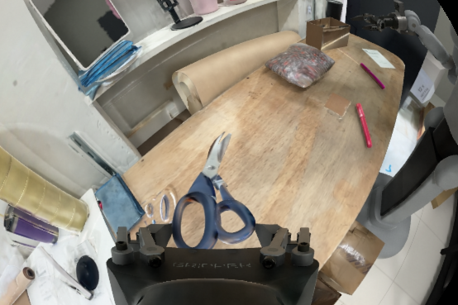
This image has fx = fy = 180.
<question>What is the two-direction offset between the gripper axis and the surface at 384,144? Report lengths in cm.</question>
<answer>right: 41.1cm; up: 10.8cm</answer>
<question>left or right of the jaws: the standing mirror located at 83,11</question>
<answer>left</answer>
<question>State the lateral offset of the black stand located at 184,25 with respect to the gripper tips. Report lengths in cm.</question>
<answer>left: 7.5cm</answer>
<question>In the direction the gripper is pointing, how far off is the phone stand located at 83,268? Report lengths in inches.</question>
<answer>5.6in</answer>
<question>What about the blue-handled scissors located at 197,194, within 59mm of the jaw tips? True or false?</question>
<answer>true</answer>
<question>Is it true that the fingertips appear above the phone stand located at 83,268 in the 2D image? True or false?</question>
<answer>true</answer>
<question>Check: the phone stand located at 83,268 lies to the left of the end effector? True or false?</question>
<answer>true</answer>
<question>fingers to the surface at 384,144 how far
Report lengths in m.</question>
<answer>0.443m</answer>
